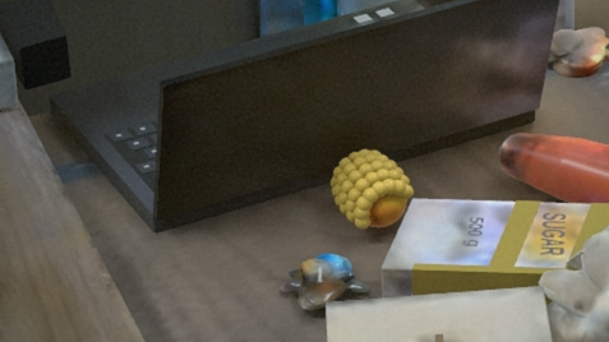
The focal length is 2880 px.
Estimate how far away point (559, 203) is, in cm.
222.1
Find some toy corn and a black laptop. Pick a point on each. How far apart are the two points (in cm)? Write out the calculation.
Toy corn: pixel (377, 198), depth ≈ 224.1 cm
Black laptop: pixel (165, 115), depth ≈ 218.4 cm
Difference in the image plane ≈ 17.3 cm
Depth difference = 224.1 - 218.4 = 5.7 cm
Total distance = sqrt(difference in the image plane^2 + depth difference^2) = sqrt(17.3^2 + 5.7^2) = 18.2 cm
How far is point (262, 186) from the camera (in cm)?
229.9
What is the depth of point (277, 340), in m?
2.154
